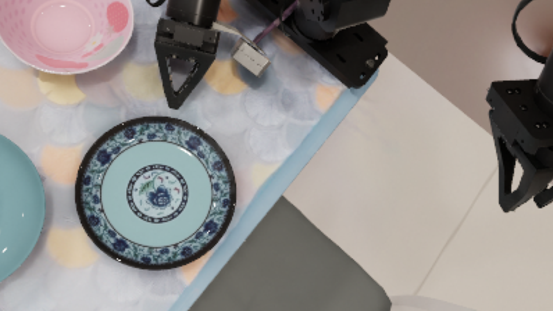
the pink bowl at (92, 27) depth from viewpoint (meters): 0.812
camera-nearest of the point at (31, 257) and the point at (316, 265): point at (31, 257)
the blue green floral plate at (142, 164) camera distance (meters): 0.792
line length the pink bowl at (92, 27) to the point at (43, 279) (meters): 0.299
true distance the blue green floral plate at (142, 164) to the point at (316, 265) (meters): 0.439
